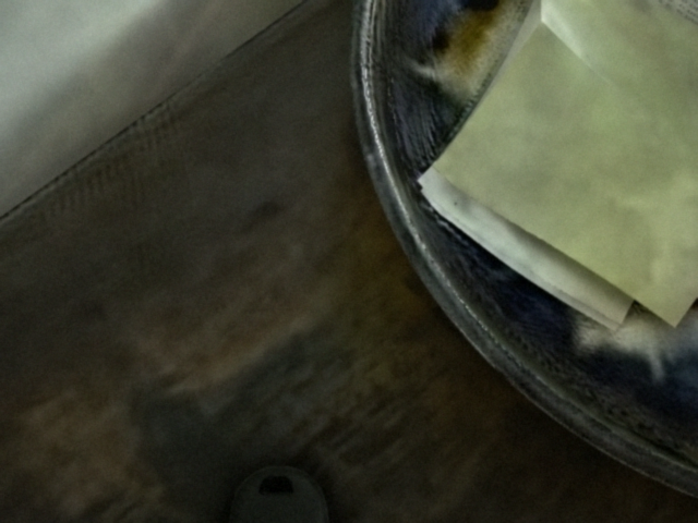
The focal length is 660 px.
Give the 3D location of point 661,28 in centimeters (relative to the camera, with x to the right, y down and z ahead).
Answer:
(11.8, -8.8, 25.0)

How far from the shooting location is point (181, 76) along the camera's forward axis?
0.839 feet

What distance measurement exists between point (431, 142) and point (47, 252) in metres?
0.141

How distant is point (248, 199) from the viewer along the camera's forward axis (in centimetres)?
24.4

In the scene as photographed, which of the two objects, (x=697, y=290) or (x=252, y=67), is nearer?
(x=697, y=290)

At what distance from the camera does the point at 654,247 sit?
0.220m

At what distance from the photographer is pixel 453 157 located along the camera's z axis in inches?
8.83

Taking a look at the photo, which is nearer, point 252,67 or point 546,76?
point 546,76

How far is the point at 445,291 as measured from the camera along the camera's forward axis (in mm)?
184

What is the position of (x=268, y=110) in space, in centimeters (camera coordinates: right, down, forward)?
(-3.1, -5.9, 25.7)

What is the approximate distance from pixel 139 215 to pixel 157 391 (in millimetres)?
65

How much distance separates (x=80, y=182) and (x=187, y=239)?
0.046 metres

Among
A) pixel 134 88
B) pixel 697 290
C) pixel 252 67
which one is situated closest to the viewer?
pixel 697 290

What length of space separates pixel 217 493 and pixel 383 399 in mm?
61

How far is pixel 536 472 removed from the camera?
0.710 ft

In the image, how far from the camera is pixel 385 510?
0.211 metres

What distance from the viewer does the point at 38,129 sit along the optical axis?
22.1 cm

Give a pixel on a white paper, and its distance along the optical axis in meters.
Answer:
(542,274), 0.218 meters
